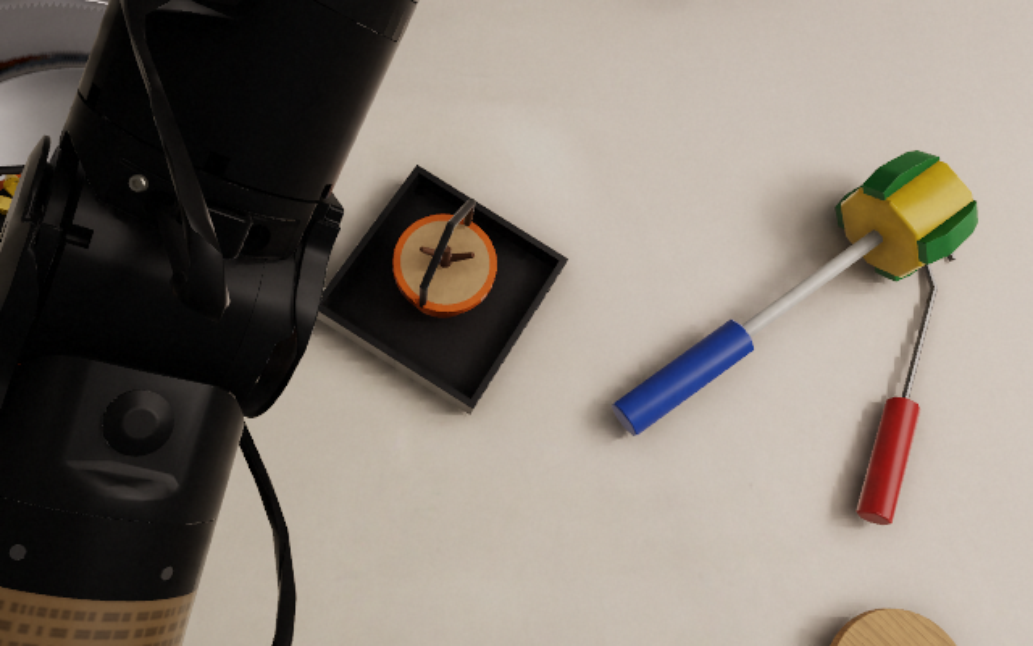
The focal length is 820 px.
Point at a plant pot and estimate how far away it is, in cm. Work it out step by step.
Position in the image: (452, 283)
Edge pixels: (397, 284), (492, 245)
Apparent span = sqrt((492 - 397)^2 + (284 - 245)^2) = 103 px
True span: about 5.6 cm
Distance = focal length * true span / apparent span = 820 * 5.6 / 103 = 44.6 cm
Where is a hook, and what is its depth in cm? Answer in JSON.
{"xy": [883, 461], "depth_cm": 46.9}
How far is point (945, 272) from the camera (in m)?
0.529
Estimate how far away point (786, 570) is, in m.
0.463
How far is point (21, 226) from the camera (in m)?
0.159
